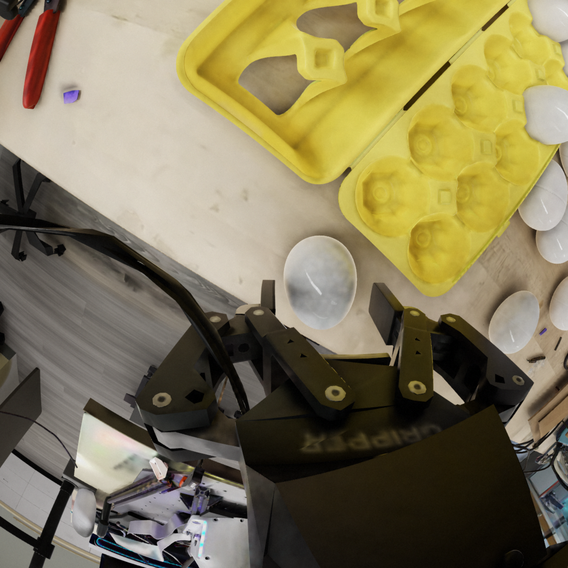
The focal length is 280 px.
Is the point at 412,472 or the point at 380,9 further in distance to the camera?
the point at 380,9

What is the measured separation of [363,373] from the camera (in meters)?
0.089

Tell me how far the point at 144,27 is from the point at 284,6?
102 mm

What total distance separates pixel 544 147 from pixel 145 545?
35.95 inches

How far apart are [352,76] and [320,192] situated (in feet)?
0.265

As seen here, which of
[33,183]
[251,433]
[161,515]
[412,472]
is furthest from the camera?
[33,183]

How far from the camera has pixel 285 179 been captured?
0.553ft

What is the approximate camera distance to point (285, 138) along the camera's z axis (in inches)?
5.94

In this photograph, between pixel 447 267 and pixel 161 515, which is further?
pixel 161 515

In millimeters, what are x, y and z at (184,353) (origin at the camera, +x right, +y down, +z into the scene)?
(-35, 24, 92)

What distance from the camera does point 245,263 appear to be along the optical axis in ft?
0.627

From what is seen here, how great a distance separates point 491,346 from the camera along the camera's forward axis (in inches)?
3.79

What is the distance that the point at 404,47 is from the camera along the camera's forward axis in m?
0.122

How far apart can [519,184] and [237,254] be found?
208 mm

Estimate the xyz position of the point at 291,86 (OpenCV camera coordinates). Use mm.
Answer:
(5, -122, 144)

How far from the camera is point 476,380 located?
10.1 centimetres

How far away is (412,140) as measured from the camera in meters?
0.155
